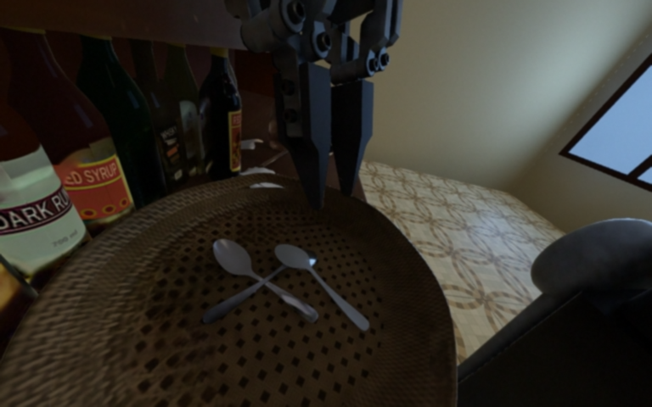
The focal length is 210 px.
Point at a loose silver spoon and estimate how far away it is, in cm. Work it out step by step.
Location: (292, 257)
Edges: (279, 245), (367, 319)
Apparent size = √((367 − 279)² + (319 − 245)²) = 115 px
True size ≈ 18.1 cm
Depth = focal length × true size ÷ apparent size = 210 × 18.1 ÷ 115 = 33.1 cm
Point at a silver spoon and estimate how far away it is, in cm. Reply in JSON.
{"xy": [215, 315], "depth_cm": 26.2}
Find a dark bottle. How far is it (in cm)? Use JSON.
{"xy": [227, 139], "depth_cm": 44.6}
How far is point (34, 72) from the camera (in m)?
0.194
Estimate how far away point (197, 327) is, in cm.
24.9
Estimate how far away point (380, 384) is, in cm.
24.1
